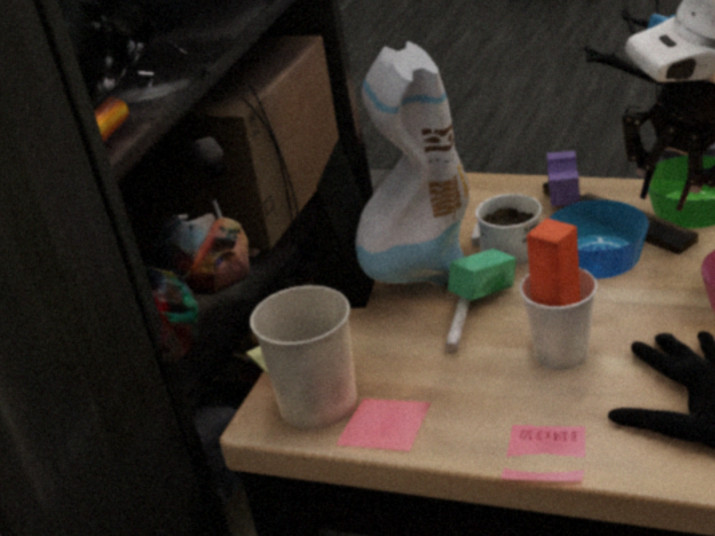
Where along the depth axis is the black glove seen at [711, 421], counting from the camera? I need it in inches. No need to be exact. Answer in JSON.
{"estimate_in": 41}

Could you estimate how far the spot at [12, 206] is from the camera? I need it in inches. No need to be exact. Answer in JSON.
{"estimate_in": 48}

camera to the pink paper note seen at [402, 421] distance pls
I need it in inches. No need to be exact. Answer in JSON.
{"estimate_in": 45}

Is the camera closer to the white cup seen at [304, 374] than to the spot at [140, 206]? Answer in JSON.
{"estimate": true}

